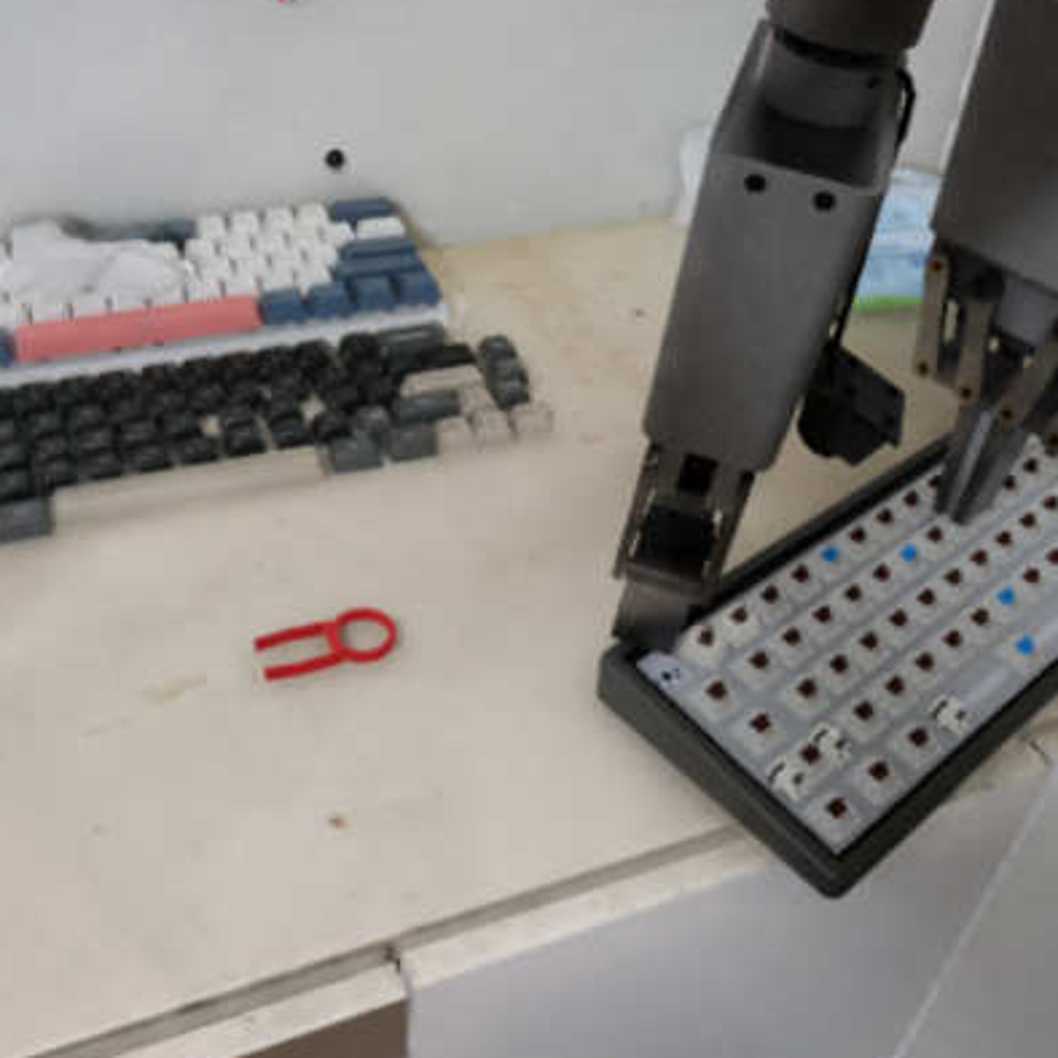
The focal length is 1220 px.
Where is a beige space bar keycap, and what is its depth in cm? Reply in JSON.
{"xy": [92, 495], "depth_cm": 52.6}
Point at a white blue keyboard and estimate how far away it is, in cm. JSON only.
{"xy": [302, 275], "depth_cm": 64.3}
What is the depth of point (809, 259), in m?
0.302
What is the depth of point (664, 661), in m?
0.456
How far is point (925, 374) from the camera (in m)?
0.492
